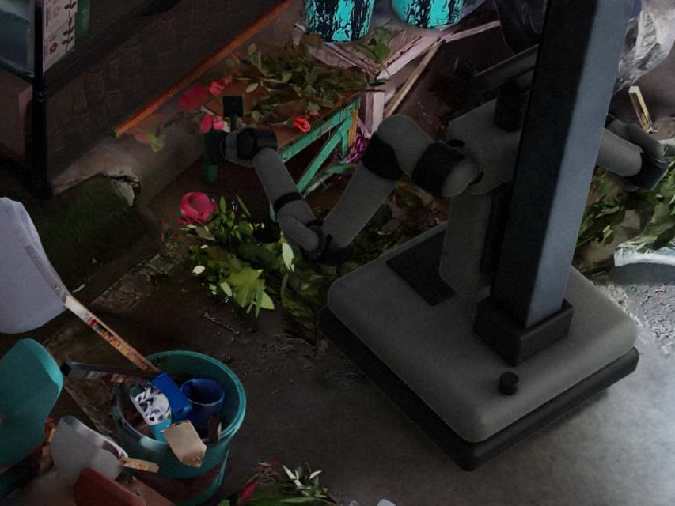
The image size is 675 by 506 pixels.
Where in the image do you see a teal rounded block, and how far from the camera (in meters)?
(13,377), 3.638 meters

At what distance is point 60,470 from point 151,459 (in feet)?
0.669

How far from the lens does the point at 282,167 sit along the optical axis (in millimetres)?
4002

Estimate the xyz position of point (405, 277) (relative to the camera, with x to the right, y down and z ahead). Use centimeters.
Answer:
(13.9, 4.9, 415.0)

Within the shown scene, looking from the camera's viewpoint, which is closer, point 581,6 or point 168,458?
point 581,6

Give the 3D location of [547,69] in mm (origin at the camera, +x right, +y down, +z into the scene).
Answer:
(368, -323, 3564)

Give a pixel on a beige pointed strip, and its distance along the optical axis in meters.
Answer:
(191, 447), 3.767 meters

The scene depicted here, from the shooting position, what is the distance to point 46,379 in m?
3.630

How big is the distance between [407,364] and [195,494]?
0.492 meters

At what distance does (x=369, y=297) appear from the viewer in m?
4.112

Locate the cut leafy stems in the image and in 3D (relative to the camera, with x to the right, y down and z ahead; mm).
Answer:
[331,86], at (-14, -365, 4442)

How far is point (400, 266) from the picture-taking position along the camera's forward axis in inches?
164.14

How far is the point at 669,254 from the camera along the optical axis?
4465 millimetres

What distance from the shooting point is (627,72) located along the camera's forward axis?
4515 millimetres

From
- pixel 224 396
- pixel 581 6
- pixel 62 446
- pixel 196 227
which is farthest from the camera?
pixel 196 227

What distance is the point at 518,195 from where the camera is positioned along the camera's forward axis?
379.3 cm

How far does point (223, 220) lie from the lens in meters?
4.397

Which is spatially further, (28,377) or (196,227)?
(196,227)

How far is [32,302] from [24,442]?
284mm

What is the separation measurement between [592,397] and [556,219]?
0.540 m

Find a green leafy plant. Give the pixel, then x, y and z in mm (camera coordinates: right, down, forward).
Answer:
(248, 266), at (-190, 30, 4350)
